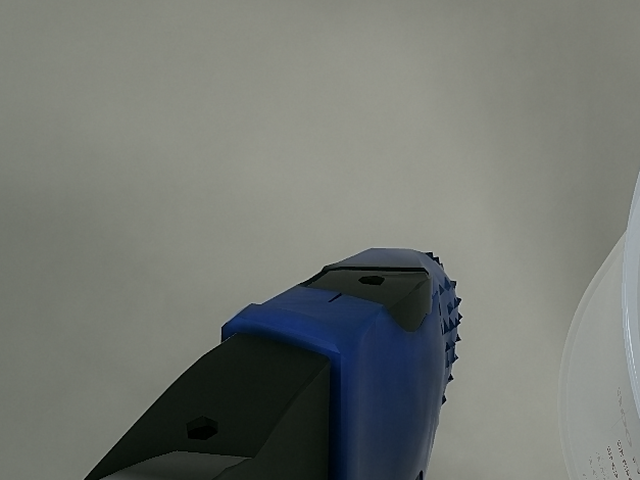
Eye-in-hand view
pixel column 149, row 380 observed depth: 0.199m
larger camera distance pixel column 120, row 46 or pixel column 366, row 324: Pixel column 120, row 46
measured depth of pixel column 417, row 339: 0.100m
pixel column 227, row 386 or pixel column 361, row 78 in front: Pixel column 227, row 386
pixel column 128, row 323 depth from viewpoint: 0.201m
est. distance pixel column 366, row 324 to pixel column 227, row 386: 0.012m
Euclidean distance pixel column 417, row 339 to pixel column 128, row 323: 0.108m
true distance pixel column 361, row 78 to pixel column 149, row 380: 0.061m
